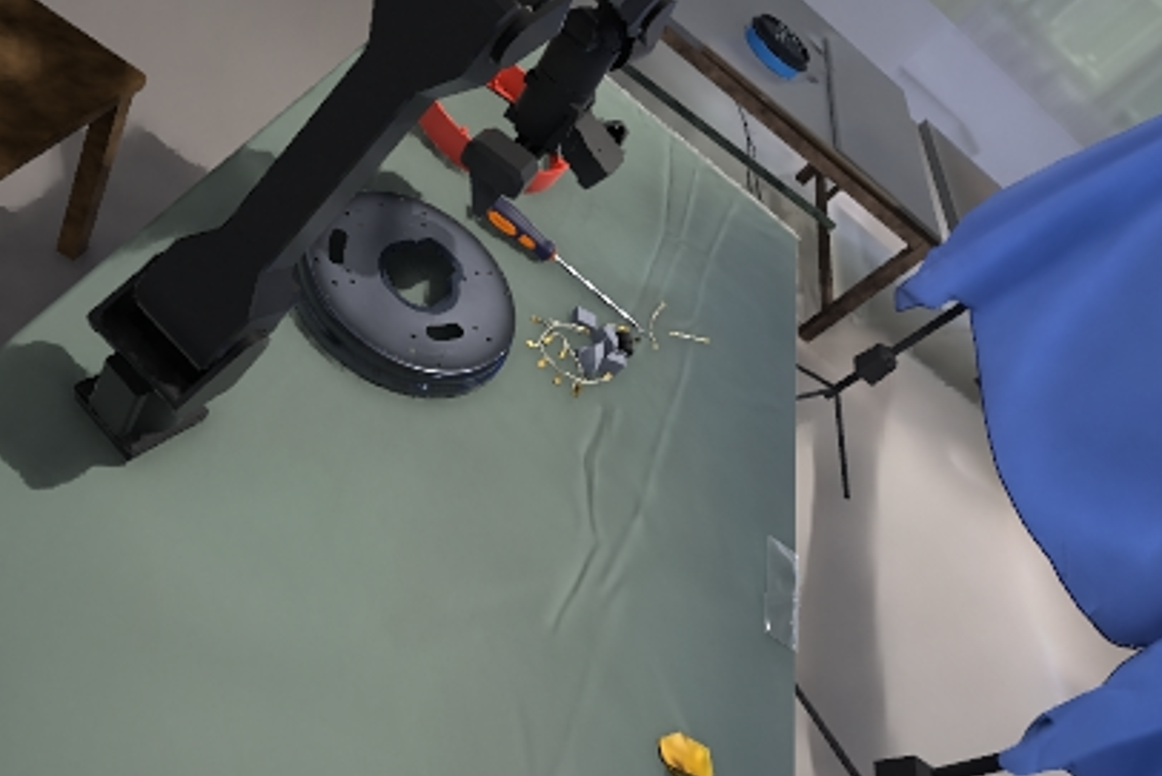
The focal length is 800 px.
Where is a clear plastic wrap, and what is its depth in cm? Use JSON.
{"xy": [774, 602], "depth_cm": 84.7}
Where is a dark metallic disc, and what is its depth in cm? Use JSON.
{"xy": [382, 342], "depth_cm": 70.5}
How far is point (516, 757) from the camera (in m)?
0.598
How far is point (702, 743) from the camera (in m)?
0.703
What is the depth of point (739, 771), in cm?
70.9
